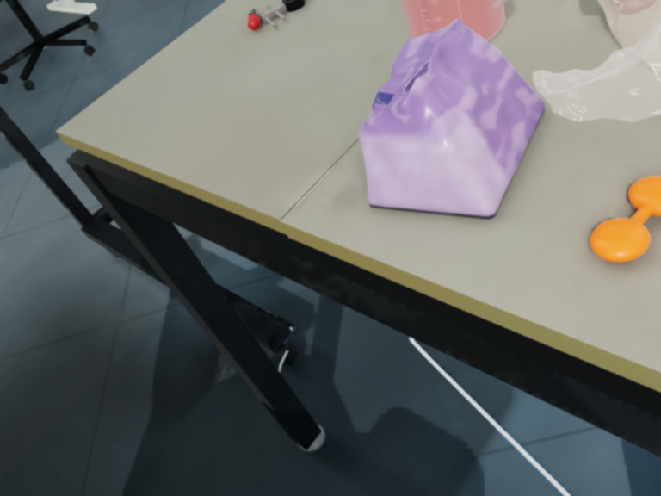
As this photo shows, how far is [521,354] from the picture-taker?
32.8cm

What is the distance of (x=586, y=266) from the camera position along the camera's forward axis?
0.332 m

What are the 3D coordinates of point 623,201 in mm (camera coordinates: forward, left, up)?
(355, -178, 28)

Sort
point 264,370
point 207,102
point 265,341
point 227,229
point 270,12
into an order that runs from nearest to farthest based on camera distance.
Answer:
point 227,229, point 207,102, point 270,12, point 264,370, point 265,341

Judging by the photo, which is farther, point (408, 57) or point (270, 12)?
point (270, 12)

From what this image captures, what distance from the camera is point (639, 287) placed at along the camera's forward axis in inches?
12.32

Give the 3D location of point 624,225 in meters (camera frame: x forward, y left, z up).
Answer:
(0.326, -0.164, 0.013)

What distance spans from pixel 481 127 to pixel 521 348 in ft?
0.474

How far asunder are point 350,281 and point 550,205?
14.0cm

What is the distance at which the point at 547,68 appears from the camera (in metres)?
0.471

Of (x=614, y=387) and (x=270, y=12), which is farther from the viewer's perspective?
(x=270, y=12)

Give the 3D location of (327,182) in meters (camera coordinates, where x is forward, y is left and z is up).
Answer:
(0.462, 0.002, 0.052)

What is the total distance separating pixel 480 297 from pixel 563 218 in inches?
3.00

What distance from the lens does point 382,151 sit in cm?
38.8

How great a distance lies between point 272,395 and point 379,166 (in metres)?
0.707

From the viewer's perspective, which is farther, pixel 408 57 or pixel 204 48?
pixel 204 48

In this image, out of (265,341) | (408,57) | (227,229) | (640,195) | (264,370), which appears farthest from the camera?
(265,341)

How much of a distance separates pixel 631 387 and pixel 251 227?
0.300 metres

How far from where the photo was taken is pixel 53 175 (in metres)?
1.637

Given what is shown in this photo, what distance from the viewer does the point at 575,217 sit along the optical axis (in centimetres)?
35.9

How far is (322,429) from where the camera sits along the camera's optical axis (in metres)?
1.188

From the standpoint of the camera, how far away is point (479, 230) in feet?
1.236

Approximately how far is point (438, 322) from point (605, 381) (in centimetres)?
10.0
